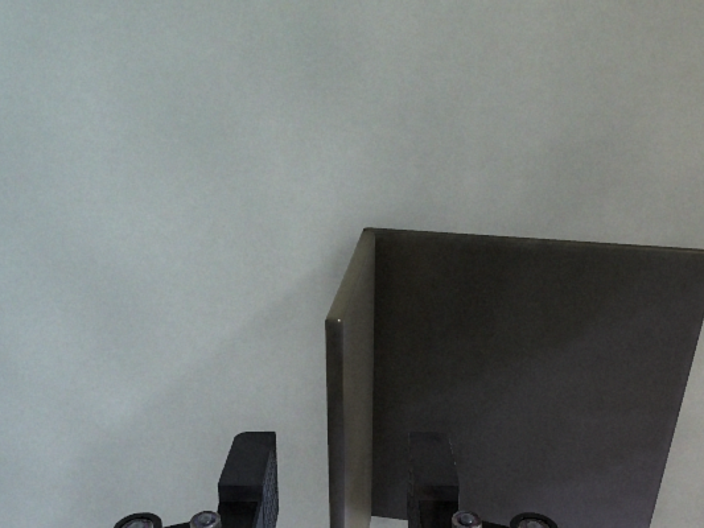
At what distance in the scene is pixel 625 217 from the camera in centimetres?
12.8

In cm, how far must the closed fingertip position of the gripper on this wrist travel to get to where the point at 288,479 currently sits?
4.6

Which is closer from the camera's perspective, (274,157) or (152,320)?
(274,157)

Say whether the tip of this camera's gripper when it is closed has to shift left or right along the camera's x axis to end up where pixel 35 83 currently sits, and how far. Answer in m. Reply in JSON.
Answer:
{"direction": "left", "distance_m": 0.063}

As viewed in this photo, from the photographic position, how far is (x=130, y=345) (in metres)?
0.162

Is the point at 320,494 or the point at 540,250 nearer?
the point at 540,250

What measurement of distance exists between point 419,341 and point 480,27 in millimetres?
66

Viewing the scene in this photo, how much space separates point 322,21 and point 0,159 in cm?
7.8

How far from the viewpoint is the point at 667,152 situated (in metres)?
0.121

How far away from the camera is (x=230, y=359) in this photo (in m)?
0.159

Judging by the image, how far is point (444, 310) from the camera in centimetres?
14.2

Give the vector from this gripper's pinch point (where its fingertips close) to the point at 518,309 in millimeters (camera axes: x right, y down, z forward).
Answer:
(37, -33, 9)

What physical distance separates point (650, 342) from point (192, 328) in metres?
0.101

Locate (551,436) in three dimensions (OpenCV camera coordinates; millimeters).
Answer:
(45, 39, 151)

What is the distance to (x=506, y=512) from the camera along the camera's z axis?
163 mm

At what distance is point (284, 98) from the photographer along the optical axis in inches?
5.10

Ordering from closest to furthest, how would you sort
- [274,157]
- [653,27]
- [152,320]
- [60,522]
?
[653,27], [274,157], [152,320], [60,522]

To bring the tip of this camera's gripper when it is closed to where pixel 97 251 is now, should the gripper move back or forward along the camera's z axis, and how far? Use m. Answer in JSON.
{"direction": "forward", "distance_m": 0.022}

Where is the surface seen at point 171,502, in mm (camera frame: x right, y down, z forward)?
(-49, 65, 183)

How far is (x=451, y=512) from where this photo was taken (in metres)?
0.111

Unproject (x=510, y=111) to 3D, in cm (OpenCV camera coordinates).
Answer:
(2.9, -2.8, 12.3)

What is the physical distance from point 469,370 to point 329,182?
52 mm

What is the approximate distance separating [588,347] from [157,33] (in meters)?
0.107

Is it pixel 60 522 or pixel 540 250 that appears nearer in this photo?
pixel 540 250

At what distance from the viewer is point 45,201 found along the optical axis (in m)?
0.149

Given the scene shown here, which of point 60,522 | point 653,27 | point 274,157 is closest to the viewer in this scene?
point 653,27

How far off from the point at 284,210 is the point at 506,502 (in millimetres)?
89
